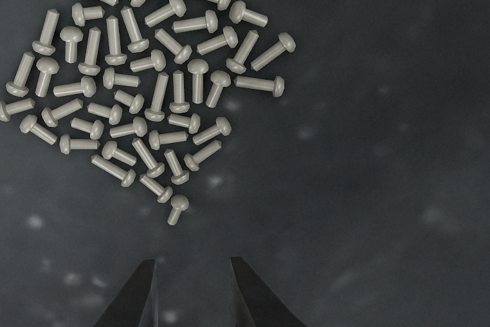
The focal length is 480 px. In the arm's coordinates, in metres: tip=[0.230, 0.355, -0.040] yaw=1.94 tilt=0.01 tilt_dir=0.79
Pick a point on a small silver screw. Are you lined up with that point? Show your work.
Small silver screw: pixel (177, 203)
Where the gripper would land: (191, 235)
Gap right in the picture ≈ -0.003 m
Gap up in the picture ≈ 0.014 m
Picture right, in the arm's axes = (cos(yaw), sin(yaw)) = (cos(1.94), sin(1.94)) = (-0.361, 0.933)
Picture up, in the arm's axes = (-sin(yaw), cos(yaw)) = (-0.933, -0.361)
Move = gap right × picture right + gap up × picture up = -0.003 × (-0.361, 0.933) + 0.014 × (-0.933, -0.361) = (-0.012, -0.008) m
New position = tip + move = (0.230, 0.355) + (-0.012, -0.008) = (0.218, 0.347) m
Length of the move = √((-0.012)² + (-0.008)²) = 0.014 m
Lined up (within 0.02 m)? 0.014 < 0.02, so yes
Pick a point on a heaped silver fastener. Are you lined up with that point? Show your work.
Heaped silver fastener: pixel (24, 74)
Where the gripper would land: (191, 235)
Gap right in the picture ≈ -0.035 m
Gap up in the picture ≈ 0.048 m
Picture right, in the arm's axes = (cos(yaw), sin(yaw)) = (cos(1.94), sin(1.94)) = (-0.361, 0.933)
Picture up, in the arm's axes = (-sin(yaw), cos(yaw)) = (-0.933, -0.361)
Move = gap right × picture right + gap up × picture up = -0.035 × (-0.361, 0.933) + 0.048 × (-0.933, -0.361) = (-0.032, -0.050) m
New position = tip + move = (0.230, 0.355) + (-0.032, -0.050) = (0.198, 0.305) m
Length of the move = √((-0.032)² + (-0.050)²) = 0.059 m
Lined up (within 0.02 m)? 0.059 ≥ 0.02, so no
